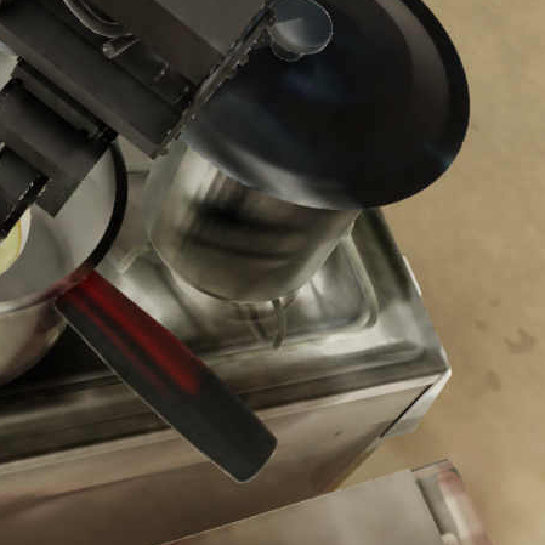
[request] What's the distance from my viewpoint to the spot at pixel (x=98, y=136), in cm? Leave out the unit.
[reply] 55.8
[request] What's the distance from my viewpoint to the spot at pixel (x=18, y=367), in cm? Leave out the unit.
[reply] 73.4
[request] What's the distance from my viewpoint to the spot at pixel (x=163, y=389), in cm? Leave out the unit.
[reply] 67.0
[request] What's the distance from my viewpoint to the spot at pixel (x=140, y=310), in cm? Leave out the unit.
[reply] 68.8
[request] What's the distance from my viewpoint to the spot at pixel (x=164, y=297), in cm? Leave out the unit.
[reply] 86.3
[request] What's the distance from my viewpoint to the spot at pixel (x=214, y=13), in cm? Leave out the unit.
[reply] 48.3
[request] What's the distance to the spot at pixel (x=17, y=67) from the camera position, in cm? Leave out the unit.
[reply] 54.0
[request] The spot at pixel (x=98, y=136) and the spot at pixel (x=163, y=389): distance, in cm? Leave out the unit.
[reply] 16.7
